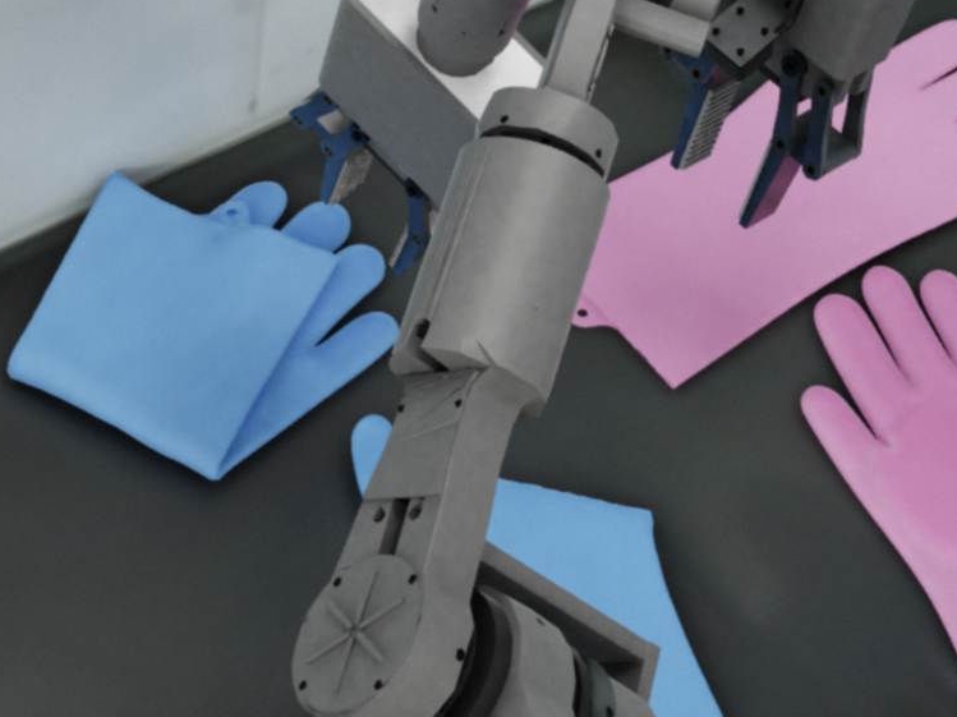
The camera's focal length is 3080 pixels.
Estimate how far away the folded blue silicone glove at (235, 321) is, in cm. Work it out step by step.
True size ≈ 15.8 cm
Edges: (74, 239), (349, 380)
Size in the image = √((349 − 74)² + (380 − 239)²) = 309 px
Depth = focal length × true size / size in the image = 3080 × 15.8 / 309 = 157.5 cm
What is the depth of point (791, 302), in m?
1.650
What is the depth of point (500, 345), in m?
1.056
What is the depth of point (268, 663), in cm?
145.2
